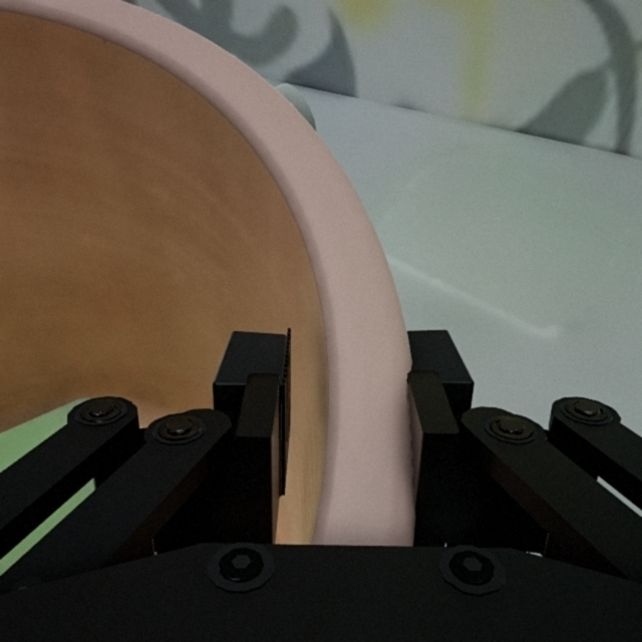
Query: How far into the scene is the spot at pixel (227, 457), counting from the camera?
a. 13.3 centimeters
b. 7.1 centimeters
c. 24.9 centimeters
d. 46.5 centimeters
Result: b.
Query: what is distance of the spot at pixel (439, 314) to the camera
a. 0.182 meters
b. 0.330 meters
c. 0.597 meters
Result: b.
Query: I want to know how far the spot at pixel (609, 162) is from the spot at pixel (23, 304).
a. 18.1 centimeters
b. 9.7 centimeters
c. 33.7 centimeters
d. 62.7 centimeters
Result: c.
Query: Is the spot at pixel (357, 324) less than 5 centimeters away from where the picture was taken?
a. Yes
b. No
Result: b.
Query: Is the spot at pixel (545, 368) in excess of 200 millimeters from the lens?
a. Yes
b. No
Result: a.
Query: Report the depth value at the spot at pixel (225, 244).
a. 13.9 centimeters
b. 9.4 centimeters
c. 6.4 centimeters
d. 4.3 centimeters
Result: a.
